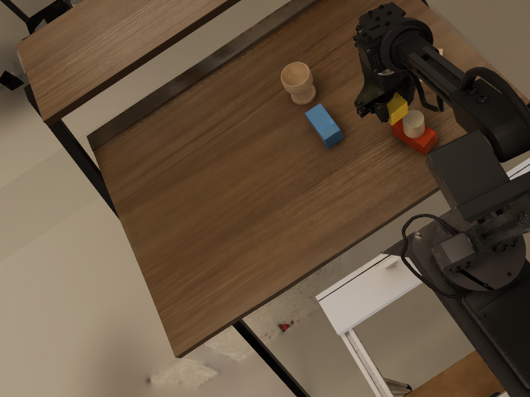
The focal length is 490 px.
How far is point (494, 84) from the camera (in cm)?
28.1
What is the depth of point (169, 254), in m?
0.763
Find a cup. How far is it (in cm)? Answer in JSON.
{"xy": [304, 92], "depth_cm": 77.6}
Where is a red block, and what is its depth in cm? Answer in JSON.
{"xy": [421, 142], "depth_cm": 69.5}
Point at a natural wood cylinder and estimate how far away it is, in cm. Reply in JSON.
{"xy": [410, 128], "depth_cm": 67.7}
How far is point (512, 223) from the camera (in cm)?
37.4
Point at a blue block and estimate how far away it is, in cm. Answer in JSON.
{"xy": [329, 128], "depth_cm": 74.4}
